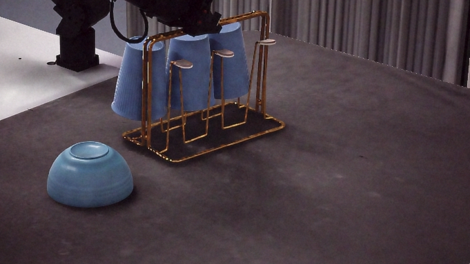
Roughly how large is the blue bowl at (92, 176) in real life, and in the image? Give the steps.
True size ≈ 11.3 cm
Edge pixels: (49, 174), (131, 174)
Size in pixels = 131 − 49 = 82 px
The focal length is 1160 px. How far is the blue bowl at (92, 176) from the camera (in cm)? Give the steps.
Distance = focal length × true size ÷ size in pixels = 1160 × 11.3 ÷ 82 = 159.9 cm
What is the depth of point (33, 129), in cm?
179.4
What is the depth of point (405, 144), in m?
1.760
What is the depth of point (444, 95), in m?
1.944
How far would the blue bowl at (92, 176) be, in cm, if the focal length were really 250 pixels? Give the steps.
Distance = focal length × true size ÷ size in pixels = 250 × 11.3 ÷ 82 = 34.5 cm
